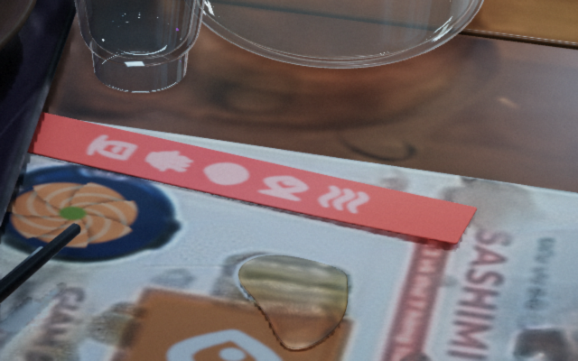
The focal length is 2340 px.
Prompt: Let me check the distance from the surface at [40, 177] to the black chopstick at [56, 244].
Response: 0.074 m

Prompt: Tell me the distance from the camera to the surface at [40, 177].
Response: 0.789 m

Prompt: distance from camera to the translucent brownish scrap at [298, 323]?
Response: 0.722 m

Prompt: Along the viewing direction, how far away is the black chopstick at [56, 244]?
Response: 0.719 m

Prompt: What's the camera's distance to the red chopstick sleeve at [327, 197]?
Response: 0.785 m

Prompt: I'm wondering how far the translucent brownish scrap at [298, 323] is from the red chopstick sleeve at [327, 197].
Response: 0.074 m

